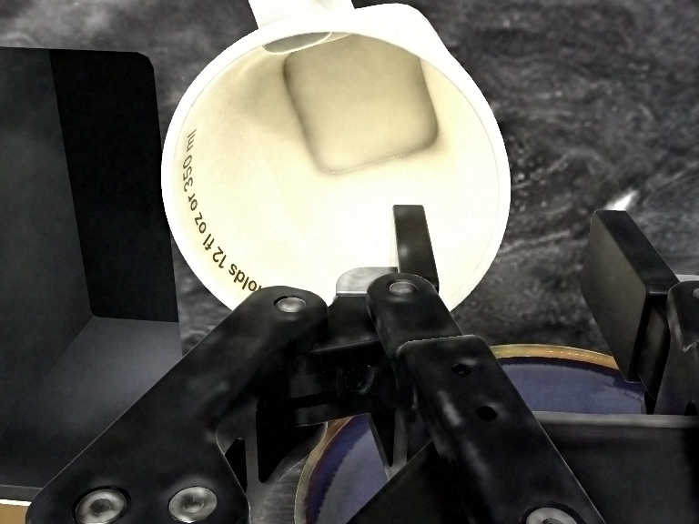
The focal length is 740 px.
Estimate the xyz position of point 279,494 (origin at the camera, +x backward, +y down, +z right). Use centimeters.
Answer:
(-39.5, 12.5, -3.7)

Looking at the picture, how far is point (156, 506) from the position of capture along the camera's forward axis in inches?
3.17

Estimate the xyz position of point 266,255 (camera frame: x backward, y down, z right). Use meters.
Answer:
(-0.240, -0.002, -0.027)

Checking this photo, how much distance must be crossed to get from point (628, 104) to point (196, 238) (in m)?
0.18

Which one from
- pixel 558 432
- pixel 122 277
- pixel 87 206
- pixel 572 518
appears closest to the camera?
pixel 572 518

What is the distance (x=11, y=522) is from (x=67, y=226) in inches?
8.37

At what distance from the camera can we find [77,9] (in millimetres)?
288

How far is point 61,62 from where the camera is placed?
71.9 cm

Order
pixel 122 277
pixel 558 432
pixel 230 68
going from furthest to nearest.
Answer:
pixel 122 277 → pixel 230 68 → pixel 558 432

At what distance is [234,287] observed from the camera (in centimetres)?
21.8

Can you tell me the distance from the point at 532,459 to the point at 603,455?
17 mm

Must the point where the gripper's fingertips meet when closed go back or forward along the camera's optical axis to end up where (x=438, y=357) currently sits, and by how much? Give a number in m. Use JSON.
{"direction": "back", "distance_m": 0.072}

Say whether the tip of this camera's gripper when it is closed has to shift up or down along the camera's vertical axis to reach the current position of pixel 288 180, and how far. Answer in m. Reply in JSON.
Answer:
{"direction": "up", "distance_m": 0.027}

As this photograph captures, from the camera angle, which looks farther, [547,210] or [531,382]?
[531,382]

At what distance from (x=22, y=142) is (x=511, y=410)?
1.493 feet

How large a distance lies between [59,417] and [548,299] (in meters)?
0.33

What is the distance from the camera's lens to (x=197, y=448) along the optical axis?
0.09 metres

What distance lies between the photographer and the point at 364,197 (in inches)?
11.09

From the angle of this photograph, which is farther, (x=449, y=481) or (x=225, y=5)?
(x=225, y=5)

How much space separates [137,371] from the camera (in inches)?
20.85

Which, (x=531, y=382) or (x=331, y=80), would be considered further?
(x=531, y=382)

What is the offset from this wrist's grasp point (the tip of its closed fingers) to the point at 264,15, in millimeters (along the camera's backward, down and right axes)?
(-15, -59, -57)

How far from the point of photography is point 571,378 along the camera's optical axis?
0.33 m

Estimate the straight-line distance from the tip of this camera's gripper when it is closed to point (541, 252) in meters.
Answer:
0.15

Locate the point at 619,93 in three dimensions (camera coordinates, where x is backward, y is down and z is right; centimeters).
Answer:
(-28.4, -6.5, 10.4)

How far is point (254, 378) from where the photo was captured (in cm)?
10.3

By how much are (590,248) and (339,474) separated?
0.775 ft
